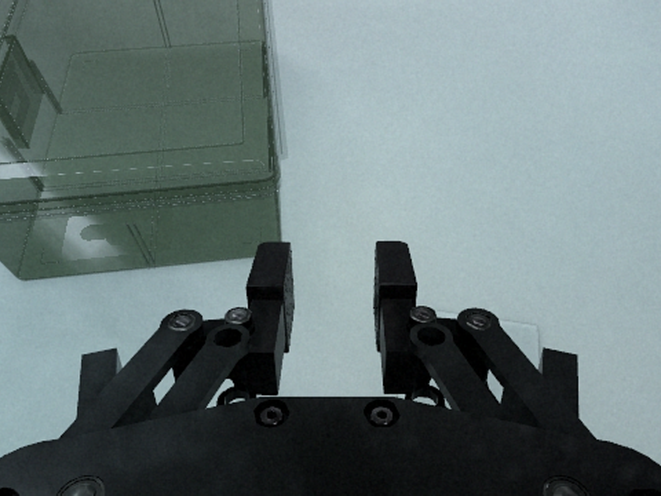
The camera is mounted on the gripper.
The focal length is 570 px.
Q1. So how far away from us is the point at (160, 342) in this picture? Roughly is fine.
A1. 10 centimeters from the camera.

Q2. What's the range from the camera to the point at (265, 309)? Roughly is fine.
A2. Looks like 11 centimeters.

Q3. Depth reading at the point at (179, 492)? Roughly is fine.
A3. About 7 centimeters from the camera.

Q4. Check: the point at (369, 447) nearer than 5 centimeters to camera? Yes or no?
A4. no

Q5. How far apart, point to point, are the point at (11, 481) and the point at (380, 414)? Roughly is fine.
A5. It's about 5 centimeters.

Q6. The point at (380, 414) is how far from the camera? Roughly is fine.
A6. The point at (380, 414) sits about 8 centimeters away.

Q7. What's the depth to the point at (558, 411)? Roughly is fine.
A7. 8 centimeters from the camera.

